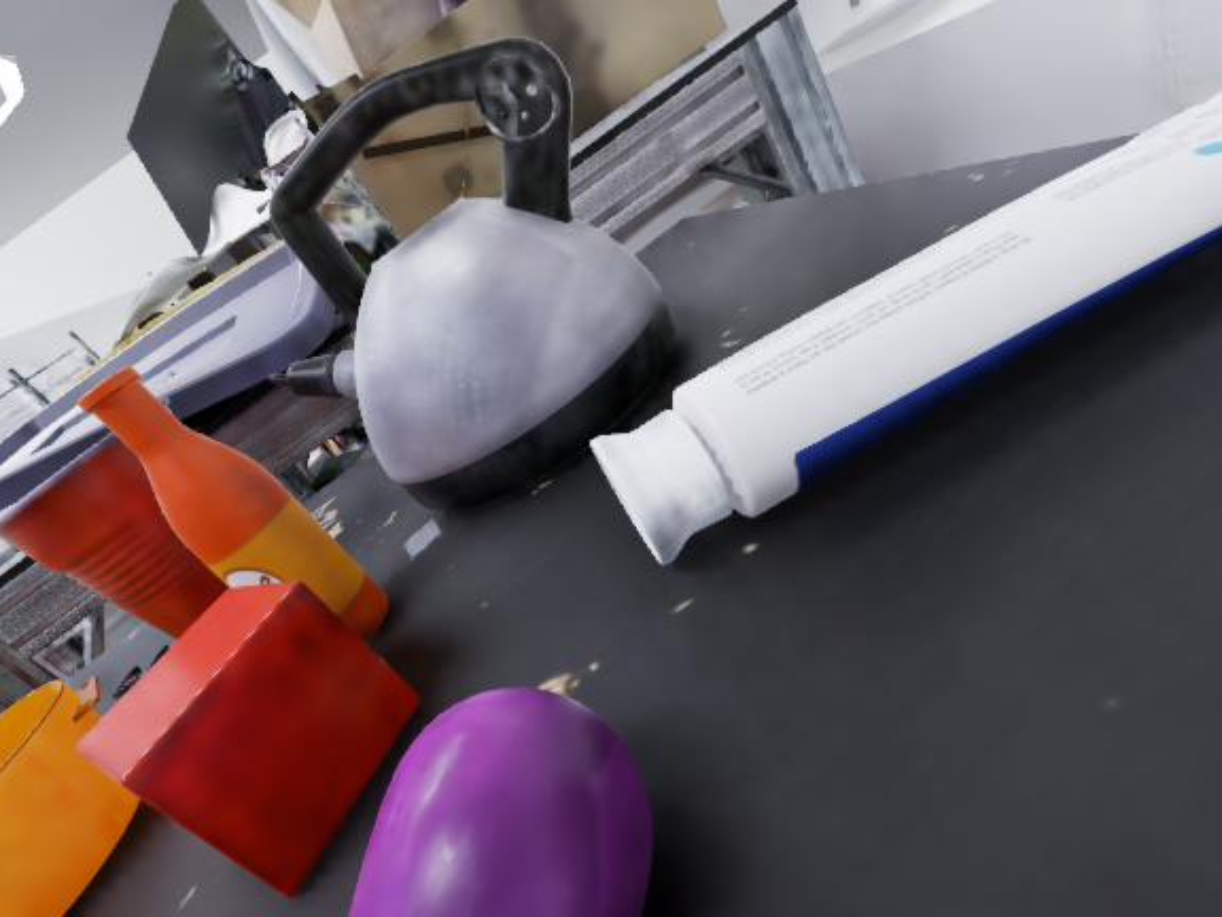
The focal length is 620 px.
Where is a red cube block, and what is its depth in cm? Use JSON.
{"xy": [228, 699], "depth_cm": 12.8}
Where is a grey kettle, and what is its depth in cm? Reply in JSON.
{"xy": [516, 332], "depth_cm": 20.5}
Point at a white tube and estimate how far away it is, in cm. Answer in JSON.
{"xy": [966, 315], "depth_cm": 11.8}
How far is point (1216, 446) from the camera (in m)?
0.094
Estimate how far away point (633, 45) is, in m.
0.641
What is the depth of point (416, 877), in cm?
7.3
